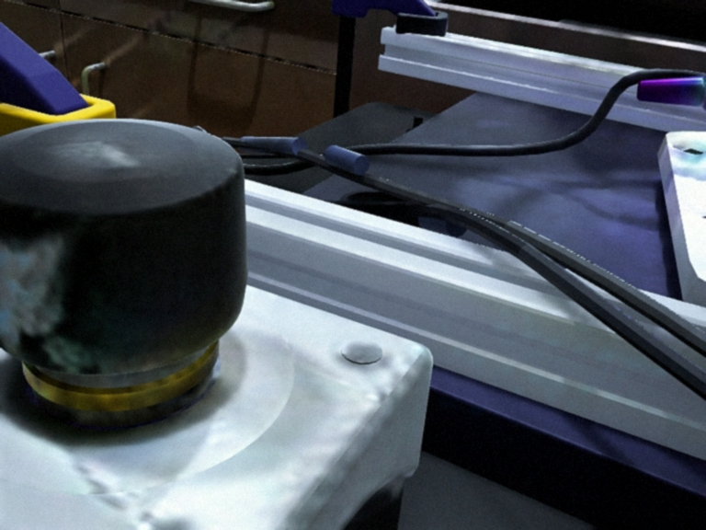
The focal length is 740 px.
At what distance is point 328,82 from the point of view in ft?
2.60

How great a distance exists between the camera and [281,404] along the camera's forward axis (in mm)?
113

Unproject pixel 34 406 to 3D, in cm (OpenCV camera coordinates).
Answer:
(-4.7, 2.1, 10.8)

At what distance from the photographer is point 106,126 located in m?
0.11

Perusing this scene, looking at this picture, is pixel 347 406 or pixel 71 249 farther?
pixel 347 406

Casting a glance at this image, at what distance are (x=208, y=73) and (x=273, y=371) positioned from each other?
0.81m

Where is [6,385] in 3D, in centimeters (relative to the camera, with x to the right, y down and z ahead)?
(-5.2, 1.8, 11.2)

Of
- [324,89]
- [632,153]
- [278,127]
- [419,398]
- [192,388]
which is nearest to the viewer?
[192,388]

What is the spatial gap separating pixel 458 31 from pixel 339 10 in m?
0.13

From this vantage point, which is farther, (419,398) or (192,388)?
(419,398)

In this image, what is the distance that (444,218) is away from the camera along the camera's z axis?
8.00 inches

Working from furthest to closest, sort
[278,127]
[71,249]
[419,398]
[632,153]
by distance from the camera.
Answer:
1. [278,127]
2. [632,153]
3. [419,398]
4. [71,249]

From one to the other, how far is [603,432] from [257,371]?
0.307 feet

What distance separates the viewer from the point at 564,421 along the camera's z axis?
0.18 meters

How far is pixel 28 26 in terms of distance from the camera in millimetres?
1005

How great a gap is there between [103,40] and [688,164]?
830 mm

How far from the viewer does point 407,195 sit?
0.22 meters

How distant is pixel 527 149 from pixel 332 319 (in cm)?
19.7

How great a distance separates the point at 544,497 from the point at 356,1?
347 millimetres

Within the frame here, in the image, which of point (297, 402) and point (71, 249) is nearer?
point (71, 249)

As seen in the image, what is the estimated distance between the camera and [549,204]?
0.29 metres

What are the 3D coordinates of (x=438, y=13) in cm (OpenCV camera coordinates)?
(5.3, -15.5, 45.5)

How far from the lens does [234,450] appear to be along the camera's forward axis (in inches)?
4.09
